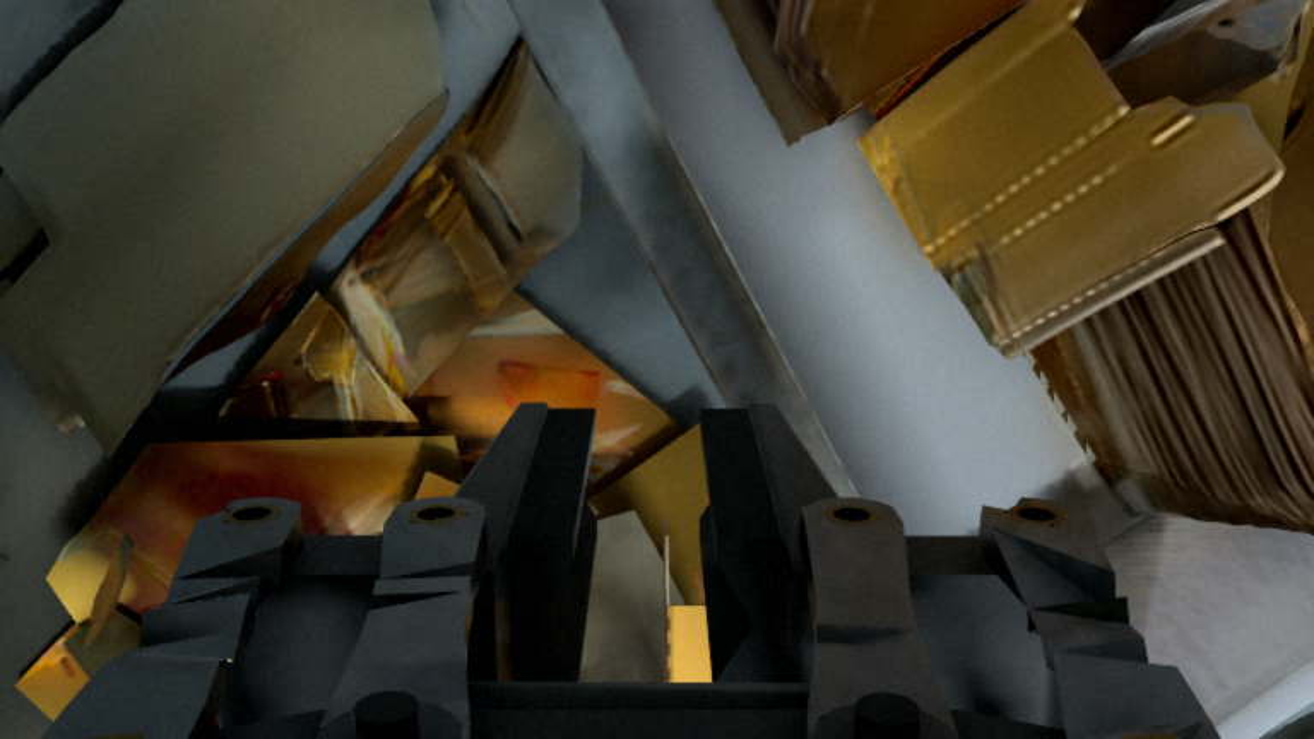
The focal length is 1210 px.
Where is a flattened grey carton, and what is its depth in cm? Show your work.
Location: (291, 89)
Endpoints: (80, 44), (303, 277)
Span in pixels = √((303 - 80)² + (277 - 44)²) = 323 px
Physical span ≈ 7.6 cm
Depth = focal length · physical span / span in pixels = 1210 · 7.6 / 323 = 28.5 cm
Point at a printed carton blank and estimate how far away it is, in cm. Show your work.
Location: (462, 240)
Endpoints: (412, 182), (530, 270)
Span in pixels = √((530 - 412)² + (270 - 182)²) = 147 px
Physical span ≈ 4.0 cm
Depth = focal length · physical span / span in pixels = 1210 · 4.0 / 147 = 32.9 cm
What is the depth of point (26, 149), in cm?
29.4
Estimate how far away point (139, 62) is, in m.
0.294
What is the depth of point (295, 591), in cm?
12.6
